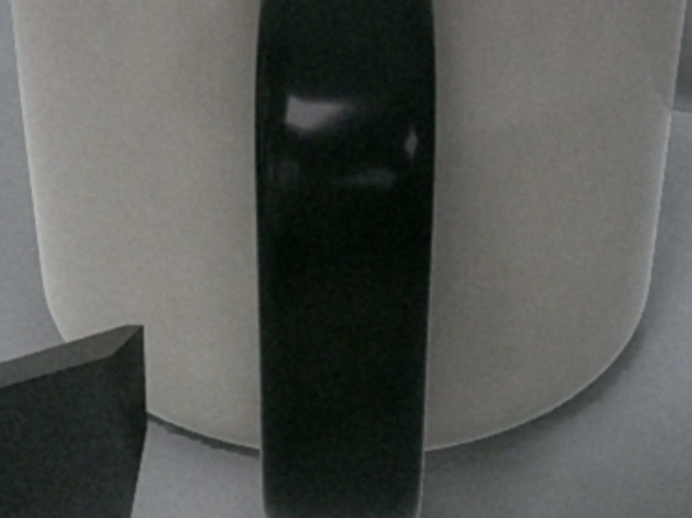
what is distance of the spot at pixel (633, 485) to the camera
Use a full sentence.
Judging by eye, the spot at pixel (633, 485) is 171 millimeters from the camera.
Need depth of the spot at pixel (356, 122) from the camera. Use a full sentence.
Seen from the camera, the spot at pixel (356, 122) lies at a depth of 115 millimeters.
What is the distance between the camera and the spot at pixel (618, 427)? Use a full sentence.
The image puts the spot at pixel (618, 427) at a depth of 181 millimeters.
